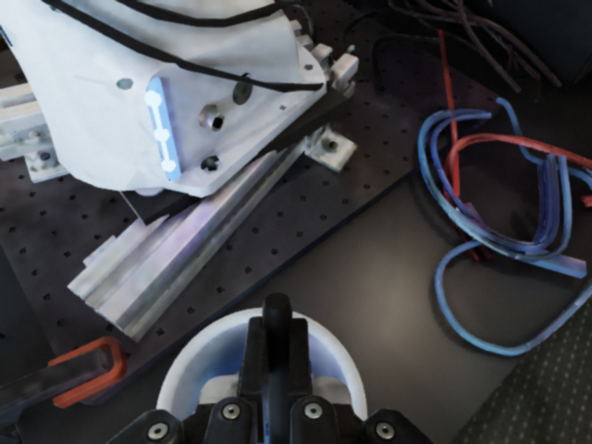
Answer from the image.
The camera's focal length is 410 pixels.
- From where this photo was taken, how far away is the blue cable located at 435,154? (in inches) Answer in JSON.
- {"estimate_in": 14.1}
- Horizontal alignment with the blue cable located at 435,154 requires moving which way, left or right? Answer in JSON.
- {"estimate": "right"}
